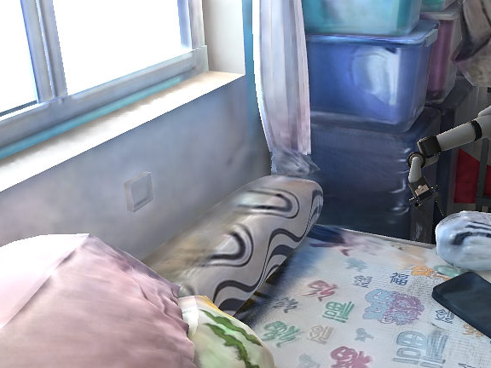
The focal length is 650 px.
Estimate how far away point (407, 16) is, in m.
2.12
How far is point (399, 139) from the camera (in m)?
2.22
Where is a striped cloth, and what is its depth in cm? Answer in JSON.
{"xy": [480, 244], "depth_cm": 193.4}
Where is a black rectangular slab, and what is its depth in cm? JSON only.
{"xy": [459, 297], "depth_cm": 180.6}
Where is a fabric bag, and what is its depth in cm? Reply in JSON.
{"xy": [490, 54], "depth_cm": 240.6}
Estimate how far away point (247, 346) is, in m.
1.43
